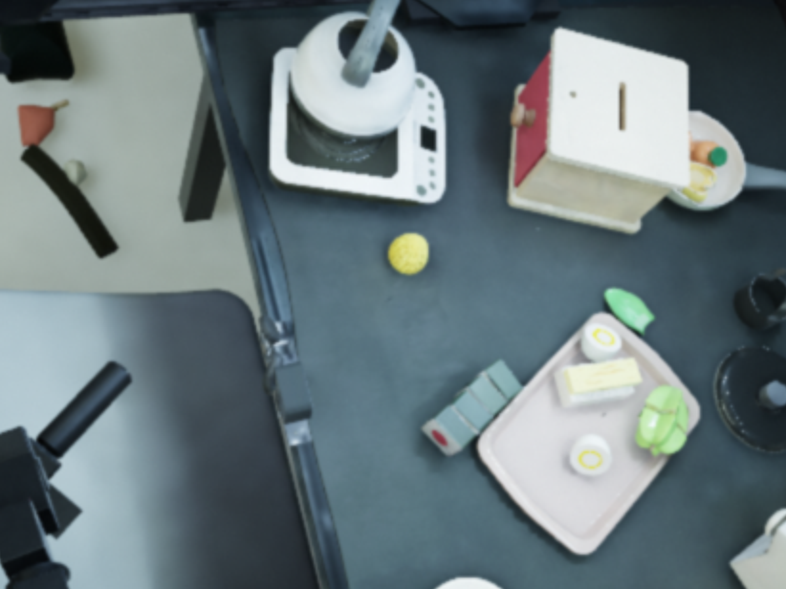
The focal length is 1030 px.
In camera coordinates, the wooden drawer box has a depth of 100.1 cm.
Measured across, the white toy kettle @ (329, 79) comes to 12.0 cm.
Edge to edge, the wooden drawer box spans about 17.9 cm.
